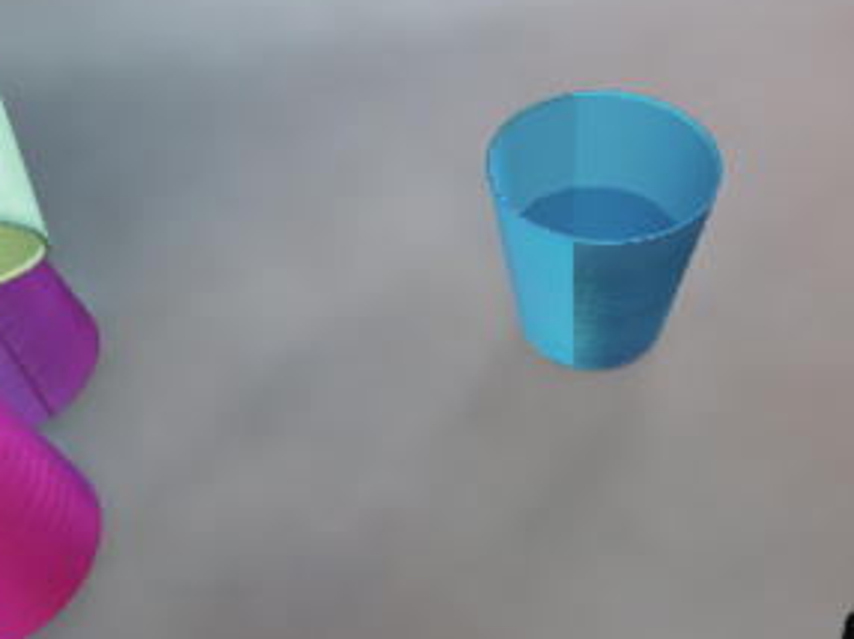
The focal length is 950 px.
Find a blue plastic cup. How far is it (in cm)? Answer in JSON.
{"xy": [610, 288], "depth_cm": 30.3}
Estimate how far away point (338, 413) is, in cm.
35.3
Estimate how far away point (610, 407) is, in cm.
34.2
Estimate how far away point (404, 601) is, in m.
0.301
